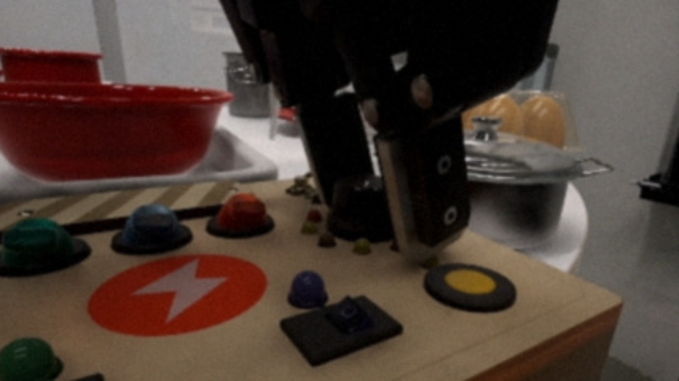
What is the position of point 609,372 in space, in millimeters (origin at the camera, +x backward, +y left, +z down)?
(-1096, -761, 510)

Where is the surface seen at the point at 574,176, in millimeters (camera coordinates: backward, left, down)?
(-194, -112, -6)

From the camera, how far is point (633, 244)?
3.374 feet

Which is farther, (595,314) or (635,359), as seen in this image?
(635,359)

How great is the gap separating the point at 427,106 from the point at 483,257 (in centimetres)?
6.6

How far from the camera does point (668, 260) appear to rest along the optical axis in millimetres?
959

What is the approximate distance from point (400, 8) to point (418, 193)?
1.60 inches

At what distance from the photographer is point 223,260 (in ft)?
0.388

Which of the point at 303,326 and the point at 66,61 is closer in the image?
the point at 303,326

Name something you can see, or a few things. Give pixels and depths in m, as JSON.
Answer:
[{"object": "red bowl", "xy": [47, 118], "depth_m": 0.229}]

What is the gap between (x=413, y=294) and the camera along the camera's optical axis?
0.102 meters

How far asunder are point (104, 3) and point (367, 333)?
169.3cm

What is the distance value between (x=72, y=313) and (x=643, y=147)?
1.218m

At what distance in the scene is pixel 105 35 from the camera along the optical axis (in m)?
1.480

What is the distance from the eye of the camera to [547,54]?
1.196 metres

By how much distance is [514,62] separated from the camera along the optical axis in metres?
0.077

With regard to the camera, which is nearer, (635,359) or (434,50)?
(434,50)

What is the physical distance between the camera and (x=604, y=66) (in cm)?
107.1
